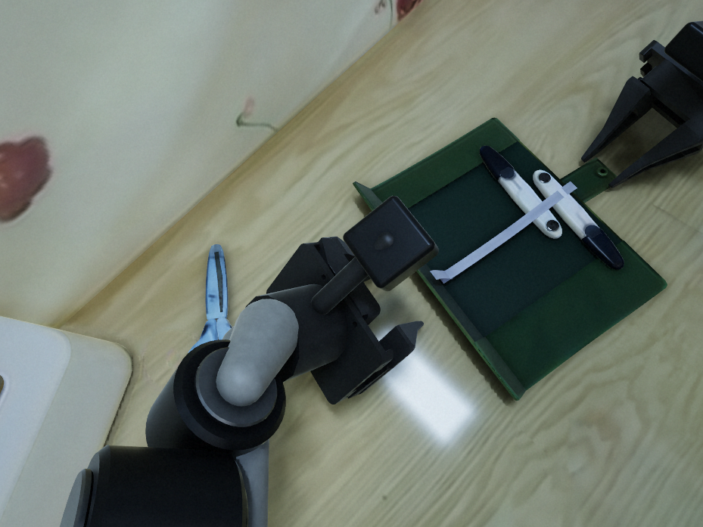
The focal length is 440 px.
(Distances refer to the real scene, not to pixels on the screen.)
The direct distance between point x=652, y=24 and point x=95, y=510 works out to 64.1 cm.
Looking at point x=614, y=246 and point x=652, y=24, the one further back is point x=652, y=24.
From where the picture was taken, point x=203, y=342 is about 39.5 cm away.
